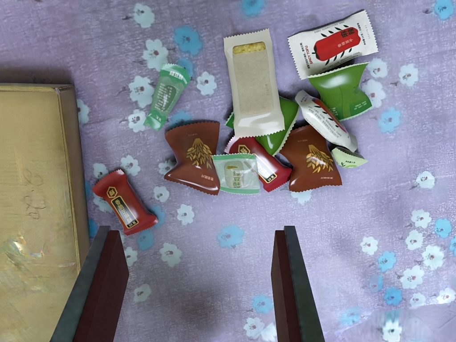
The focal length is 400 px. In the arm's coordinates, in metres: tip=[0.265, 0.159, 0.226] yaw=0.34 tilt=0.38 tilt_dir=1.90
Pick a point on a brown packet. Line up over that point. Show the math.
Brown packet: pixel (204, 137)
Spot straight below the gripper: (216, 128)
Gap right in the image ≈ -0.012 m
Gap up in the image ≈ -0.006 m
Image right, in the arm's axes = (cos(yaw), sin(yaw)) = (cos(0.34), sin(0.34)) = (0.943, 0.333)
Image up, in the arm's axes = (-sin(yaw), cos(yaw)) = (-0.333, 0.943)
Move = gap right × image right + gap up × image up = -0.012 × (0.943, 0.333) + (-0.006) × (-0.333, 0.943) = (-0.009, -0.010) m
Target = tip + move = (0.265, 0.159) + (-0.009, -0.010) = (0.256, 0.149) m
Length of the move = √((-0.009)² + (-0.010)²) = 0.013 m
Already lined up (within 0.02 m)? 0.013 < 0.02, so yes
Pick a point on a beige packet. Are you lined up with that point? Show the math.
Beige packet: pixel (243, 71)
Spot straight below the gripper: (216, 128)
Gap right in the image ≈ 0.024 m
Gap up in the image ≈ 0.054 m
Image right, in the arm's axes = (cos(yaw), sin(yaw)) = (cos(0.34), sin(0.34)) = (0.943, 0.333)
Image up, in the arm's axes = (-sin(yaw), cos(yaw)) = (-0.333, 0.943)
Move = gap right × image right + gap up × image up = 0.024 × (0.943, 0.333) + 0.054 × (-0.333, 0.943) = (0.005, 0.059) m
Target = tip + move = (0.265, 0.159) + (0.005, 0.059) = (0.270, 0.218) m
Length of the move = √(0.005² + 0.059²) = 0.059 m
Lined up (within 0.02 m)? 0.059 ≥ 0.02, so no
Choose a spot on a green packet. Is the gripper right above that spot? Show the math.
Green packet: pixel (344, 86)
Spot straight below the gripper: (216, 128)
Gap right in the image ≈ 0.113 m
Gap up in the image ≈ 0.041 m
Image right, in the arm's axes = (cos(yaw), sin(yaw)) = (cos(0.34), sin(0.34)) = (0.943, 0.333)
Image up, in the arm's axes = (-sin(yaw), cos(yaw)) = (-0.333, 0.943)
Move = gap right × image right + gap up × image up = 0.113 × (0.943, 0.333) + 0.041 × (-0.333, 0.943) = (0.093, 0.076) m
Target = tip + move = (0.265, 0.159) + (0.093, 0.076) = (0.358, 0.235) m
Length of the move = √(0.093² + 0.076²) = 0.120 m
Lined up (within 0.02 m)? 0.120 ≥ 0.02, so no
